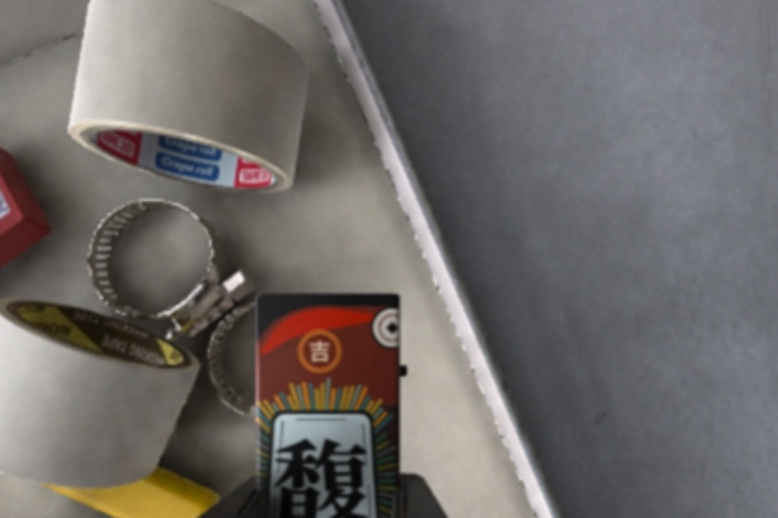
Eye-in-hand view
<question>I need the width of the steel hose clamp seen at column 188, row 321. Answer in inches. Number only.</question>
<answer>1.5</answer>
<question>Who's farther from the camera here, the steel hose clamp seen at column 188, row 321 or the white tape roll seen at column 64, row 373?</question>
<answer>steel hose clamp</answer>
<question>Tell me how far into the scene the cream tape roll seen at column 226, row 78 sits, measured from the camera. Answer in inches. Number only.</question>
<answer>4.3</answer>
